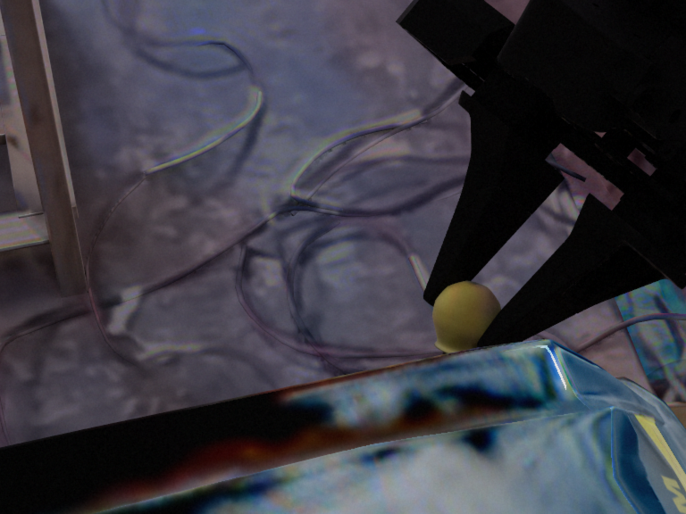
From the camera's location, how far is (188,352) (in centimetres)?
184.3

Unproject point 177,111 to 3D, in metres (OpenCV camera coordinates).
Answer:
(-0.165, -0.145, 2.035)

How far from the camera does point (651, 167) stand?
6.981ft

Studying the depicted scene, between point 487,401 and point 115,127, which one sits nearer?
point 487,401

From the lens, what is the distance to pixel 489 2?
2345 mm

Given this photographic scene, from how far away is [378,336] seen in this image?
184.7cm

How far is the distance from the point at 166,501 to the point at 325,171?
54.63 inches

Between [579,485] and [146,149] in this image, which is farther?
[146,149]

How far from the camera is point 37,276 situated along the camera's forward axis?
75.03 inches

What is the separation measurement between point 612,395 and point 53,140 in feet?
3.748

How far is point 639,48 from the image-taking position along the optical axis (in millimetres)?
680

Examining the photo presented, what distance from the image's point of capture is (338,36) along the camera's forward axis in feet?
6.876

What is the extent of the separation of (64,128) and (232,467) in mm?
1448

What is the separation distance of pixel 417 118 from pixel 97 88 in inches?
12.77

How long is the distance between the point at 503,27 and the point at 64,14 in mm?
1420

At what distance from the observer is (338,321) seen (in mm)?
1859

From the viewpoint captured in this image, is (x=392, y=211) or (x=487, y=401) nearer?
(x=487, y=401)

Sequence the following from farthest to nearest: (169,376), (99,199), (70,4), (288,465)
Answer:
(70,4) → (99,199) → (169,376) → (288,465)

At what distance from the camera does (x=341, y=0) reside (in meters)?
2.129

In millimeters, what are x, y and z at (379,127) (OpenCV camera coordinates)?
(36, -128, 2007)

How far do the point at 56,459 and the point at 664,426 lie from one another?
207 mm

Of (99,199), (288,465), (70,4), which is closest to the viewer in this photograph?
(288,465)

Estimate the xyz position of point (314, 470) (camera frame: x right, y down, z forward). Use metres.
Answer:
(-0.008, 0.063, 0.601)
